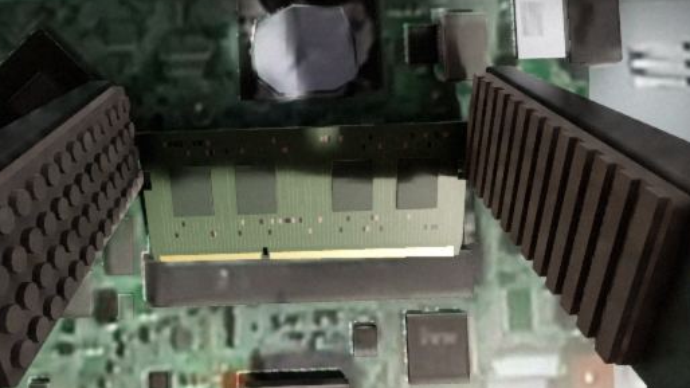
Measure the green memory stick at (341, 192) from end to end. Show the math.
True size ≈ 6.7 cm
Endpoints: (145, 199), (465, 188)
Size in the image = √((465 - 145)² + (199 - 188)²) = 320 px
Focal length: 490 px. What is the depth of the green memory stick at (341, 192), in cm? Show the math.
Depth = focal length × true size / size in the image = 490 × 6.7 / 320 = 10.3 cm
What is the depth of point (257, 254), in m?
0.106
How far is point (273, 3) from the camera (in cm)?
11.2
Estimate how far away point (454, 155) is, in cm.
10.0
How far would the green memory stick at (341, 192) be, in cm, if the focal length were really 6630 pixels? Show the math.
Depth = focal length × true size / size in the image = 6630 × 6.7 / 320 = 138.8 cm
